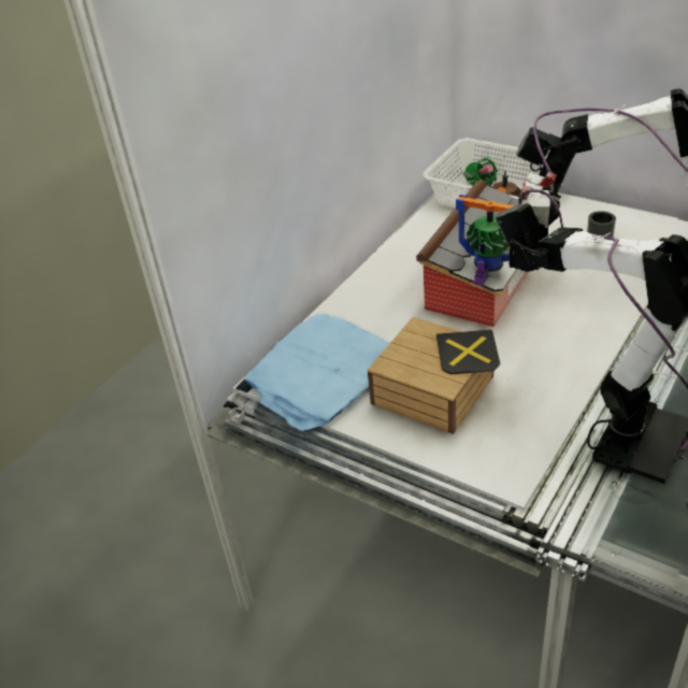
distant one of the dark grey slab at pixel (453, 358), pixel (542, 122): pixel (542, 122)
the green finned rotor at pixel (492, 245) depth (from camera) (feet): 6.3
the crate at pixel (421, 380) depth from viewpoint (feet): 5.7
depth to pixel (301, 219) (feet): 6.7
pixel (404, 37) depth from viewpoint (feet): 7.2
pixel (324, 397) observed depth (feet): 6.1
